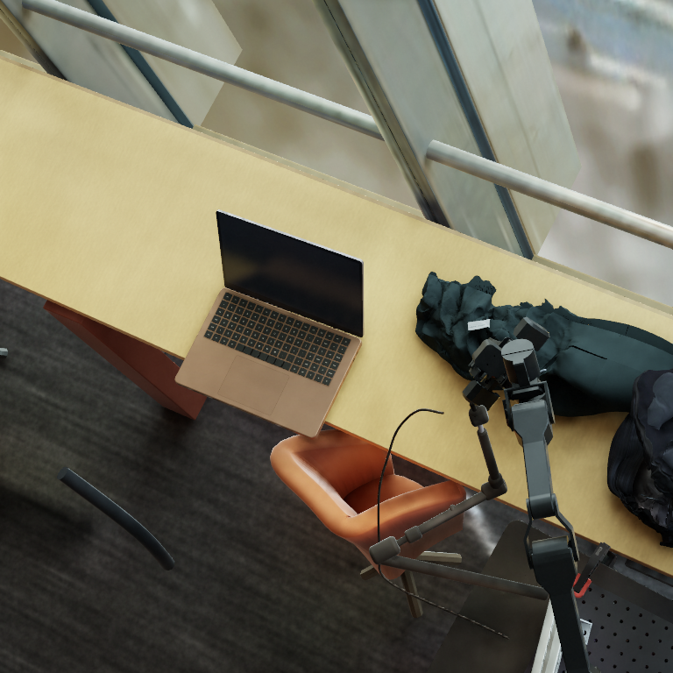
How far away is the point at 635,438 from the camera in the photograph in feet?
10.493

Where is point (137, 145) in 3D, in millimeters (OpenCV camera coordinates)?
(-425, -409, 3768)

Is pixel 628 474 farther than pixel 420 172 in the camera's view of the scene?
No

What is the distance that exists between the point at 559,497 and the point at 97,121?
1.319m

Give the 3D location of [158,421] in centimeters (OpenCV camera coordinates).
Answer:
(-44.1, 20.9, 437.0)

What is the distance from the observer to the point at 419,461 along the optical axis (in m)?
3.365

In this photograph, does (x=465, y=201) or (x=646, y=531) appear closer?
(x=646, y=531)

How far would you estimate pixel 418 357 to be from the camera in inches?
135.34

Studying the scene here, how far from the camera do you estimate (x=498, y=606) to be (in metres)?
3.220

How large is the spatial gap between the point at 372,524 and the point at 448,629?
80.1 cm

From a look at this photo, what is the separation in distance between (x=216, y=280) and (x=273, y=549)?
2.778ft

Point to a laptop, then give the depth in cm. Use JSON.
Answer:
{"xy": [232, 350], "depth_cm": 353.0}

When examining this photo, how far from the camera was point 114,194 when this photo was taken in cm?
374.0

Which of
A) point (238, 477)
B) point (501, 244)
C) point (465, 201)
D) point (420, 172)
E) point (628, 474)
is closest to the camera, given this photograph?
point (628, 474)

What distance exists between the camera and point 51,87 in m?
3.875

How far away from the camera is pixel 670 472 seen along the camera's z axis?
299.2 cm

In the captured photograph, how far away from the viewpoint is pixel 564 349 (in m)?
3.276

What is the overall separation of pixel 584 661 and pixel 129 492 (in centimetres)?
164.7
